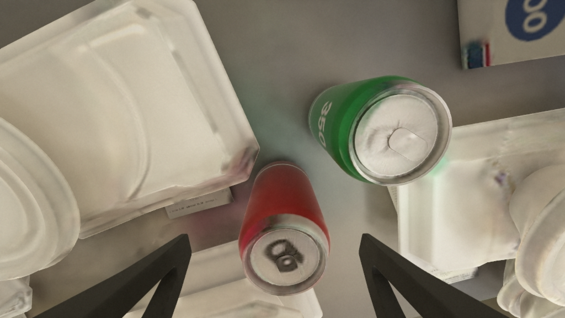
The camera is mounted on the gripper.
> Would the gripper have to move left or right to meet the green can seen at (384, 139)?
Right, no doubt.
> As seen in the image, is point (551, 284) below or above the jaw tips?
Point (551, 284) appears below the jaw tips in the image.
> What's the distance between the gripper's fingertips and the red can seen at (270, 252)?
Around 3.1 centimeters to the red can seen at (270, 252).
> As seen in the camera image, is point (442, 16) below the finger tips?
No.
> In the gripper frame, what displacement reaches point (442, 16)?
In the gripper's frame, the offset from the fingertips to point (442, 16) is 16.1 centimeters right, 13.0 centimeters up and 15.6 centimeters forward.
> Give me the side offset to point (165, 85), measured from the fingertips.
Around 7.4 centimeters left.
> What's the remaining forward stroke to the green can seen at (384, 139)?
2.6 centimeters.
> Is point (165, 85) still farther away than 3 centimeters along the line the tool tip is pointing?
Yes
